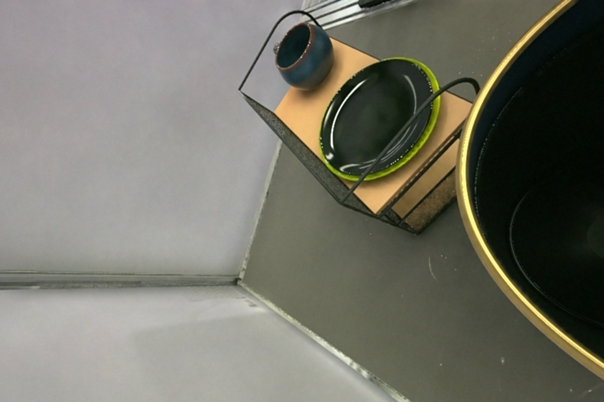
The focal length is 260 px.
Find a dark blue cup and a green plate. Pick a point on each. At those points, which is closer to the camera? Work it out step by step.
Dark blue cup: pixel (307, 47), depth: about 36.9 cm
Green plate: pixel (390, 170), depth: about 30.1 cm
Depths: 30.1 < 36.9
Closer: green plate
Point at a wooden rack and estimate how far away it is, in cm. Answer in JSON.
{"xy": [432, 175], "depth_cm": 43.7}
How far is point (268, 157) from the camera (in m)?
0.804
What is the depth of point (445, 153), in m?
0.430
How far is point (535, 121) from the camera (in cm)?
22.4
